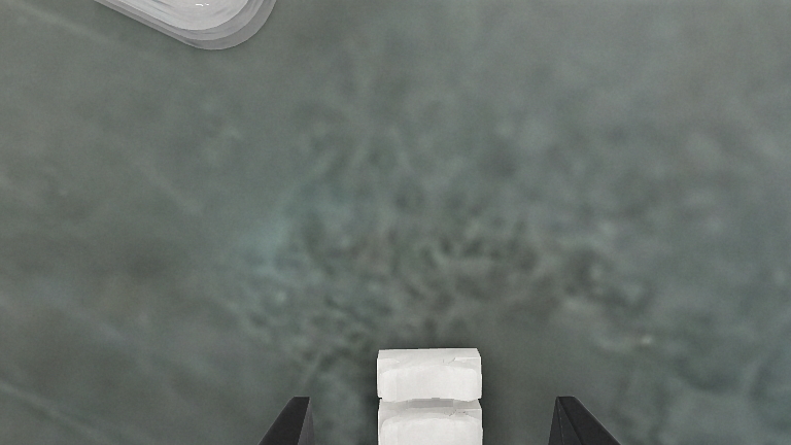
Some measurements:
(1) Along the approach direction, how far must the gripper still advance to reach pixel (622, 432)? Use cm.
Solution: 1.3
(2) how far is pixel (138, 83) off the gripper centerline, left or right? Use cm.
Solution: left: 5.6
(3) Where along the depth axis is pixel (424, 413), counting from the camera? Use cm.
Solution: 13.3
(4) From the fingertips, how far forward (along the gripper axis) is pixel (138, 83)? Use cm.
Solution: 4.8
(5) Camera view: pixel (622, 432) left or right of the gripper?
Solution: right
